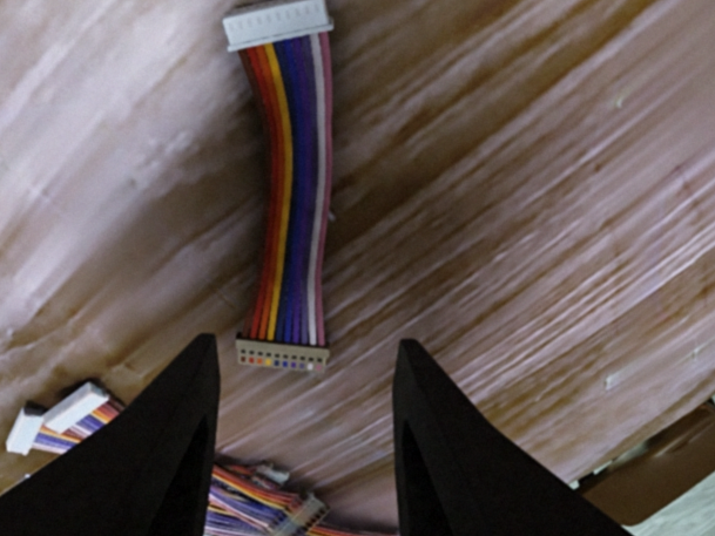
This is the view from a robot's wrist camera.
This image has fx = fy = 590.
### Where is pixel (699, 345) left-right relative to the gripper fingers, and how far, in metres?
Roughly 0.14 metres right.

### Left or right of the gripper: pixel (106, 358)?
My answer: left.

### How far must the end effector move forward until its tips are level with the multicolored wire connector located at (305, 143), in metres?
0.05 metres in the pointing direction.

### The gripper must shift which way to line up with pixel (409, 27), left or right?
My answer: right.

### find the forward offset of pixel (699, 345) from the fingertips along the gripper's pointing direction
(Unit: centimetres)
About 5 centimetres.

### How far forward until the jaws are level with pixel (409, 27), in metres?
0.05 metres.

